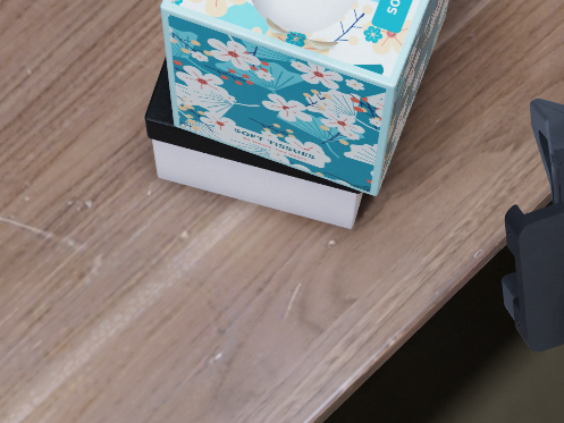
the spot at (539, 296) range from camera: 63.5 cm
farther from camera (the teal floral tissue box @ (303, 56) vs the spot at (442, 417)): The spot at (442, 417)
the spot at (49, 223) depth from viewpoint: 94.4 cm
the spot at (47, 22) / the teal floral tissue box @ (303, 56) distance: 28.8 cm
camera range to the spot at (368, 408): 179.9 cm
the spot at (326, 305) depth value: 92.7 cm
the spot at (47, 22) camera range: 99.0 cm
